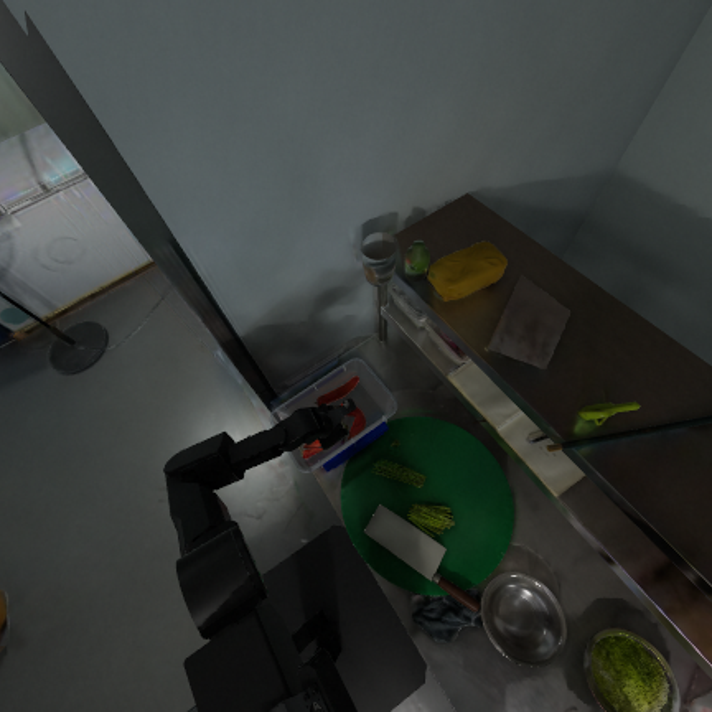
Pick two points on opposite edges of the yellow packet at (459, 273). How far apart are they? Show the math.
Physical size: about 17.1 cm
Edge pixels: (432, 286), (502, 254)
Size in pixels = sqrt((502 - 432)^2 + (286 - 254)^2) = 77 px
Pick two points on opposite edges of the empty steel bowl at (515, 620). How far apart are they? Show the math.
Physical size: about 18.8 cm
Edge pixels: (489, 637), (558, 602)
Size in pixels = sqrt((558 - 489)^2 + (637 - 602)^2) = 77 px
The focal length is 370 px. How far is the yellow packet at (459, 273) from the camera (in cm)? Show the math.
Depth = focal length * physical size / size in pixels = 370 * 17.1 / 77 = 82.2 cm
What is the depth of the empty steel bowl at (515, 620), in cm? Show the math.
Depth = focal length * physical size / size in pixels = 370 * 18.8 / 77 = 90.3 cm
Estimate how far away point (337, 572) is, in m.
1.496
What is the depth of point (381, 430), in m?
1.124
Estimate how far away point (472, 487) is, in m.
1.022
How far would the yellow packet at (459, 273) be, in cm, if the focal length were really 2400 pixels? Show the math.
Depth = focal length * physical size / size in pixels = 2400 * 17.1 / 77 = 533.0 cm
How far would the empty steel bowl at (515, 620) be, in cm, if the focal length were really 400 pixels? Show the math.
Depth = focal length * physical size / size in pixels = 400 * 18.8 / 77 = 97.7 cm
